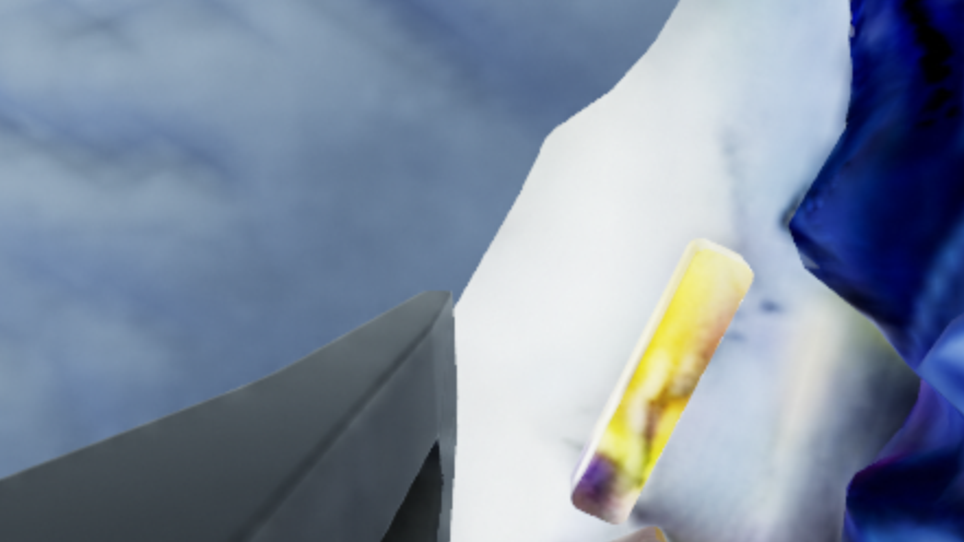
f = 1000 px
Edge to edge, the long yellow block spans 0.021 m.
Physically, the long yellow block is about 0.087 m in length.
